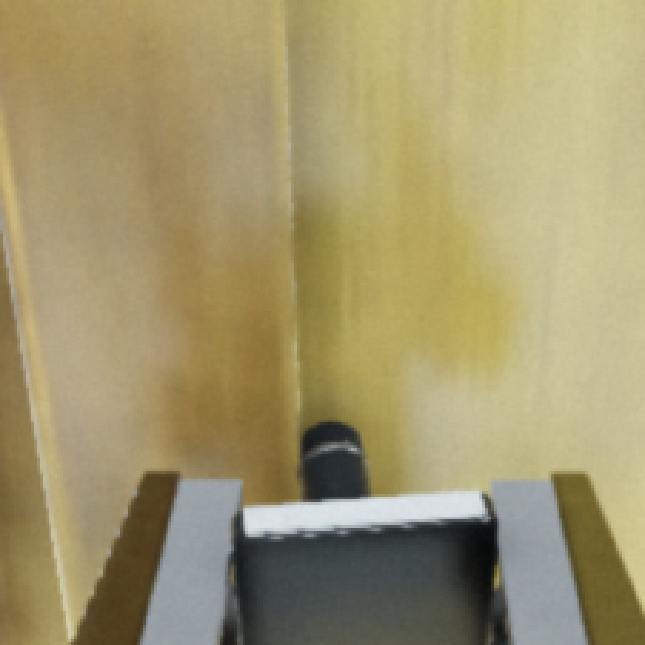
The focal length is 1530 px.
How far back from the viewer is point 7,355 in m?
0.241

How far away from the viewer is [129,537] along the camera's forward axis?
6.73 inches

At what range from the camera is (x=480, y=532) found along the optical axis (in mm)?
166

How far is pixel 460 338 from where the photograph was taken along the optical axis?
0.198 metres

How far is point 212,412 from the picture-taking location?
19.5 centimetres

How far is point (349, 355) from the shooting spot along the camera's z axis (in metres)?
0.198
